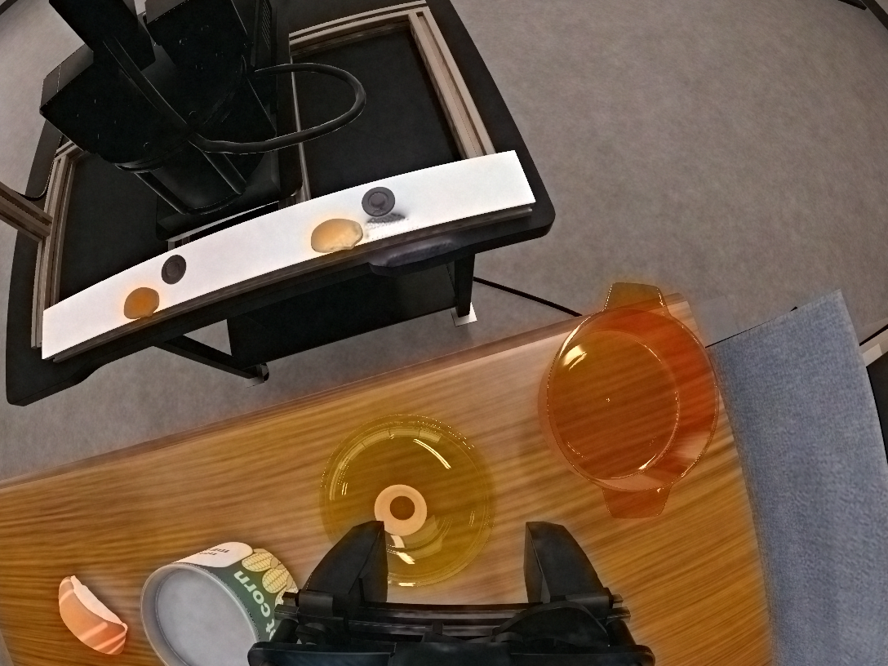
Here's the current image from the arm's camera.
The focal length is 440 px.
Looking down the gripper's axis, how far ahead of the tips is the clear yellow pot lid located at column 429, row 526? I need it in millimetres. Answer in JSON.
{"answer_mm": 40}
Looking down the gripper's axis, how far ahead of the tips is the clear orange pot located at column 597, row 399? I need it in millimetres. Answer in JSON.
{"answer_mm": 70}
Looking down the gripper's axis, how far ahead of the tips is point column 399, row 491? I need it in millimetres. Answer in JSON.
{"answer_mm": 37}
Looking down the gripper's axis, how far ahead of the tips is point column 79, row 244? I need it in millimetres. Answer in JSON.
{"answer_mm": 145}
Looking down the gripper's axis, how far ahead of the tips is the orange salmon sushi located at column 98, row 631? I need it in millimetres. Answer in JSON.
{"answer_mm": 8}
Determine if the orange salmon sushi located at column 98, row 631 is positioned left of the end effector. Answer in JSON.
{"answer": true}
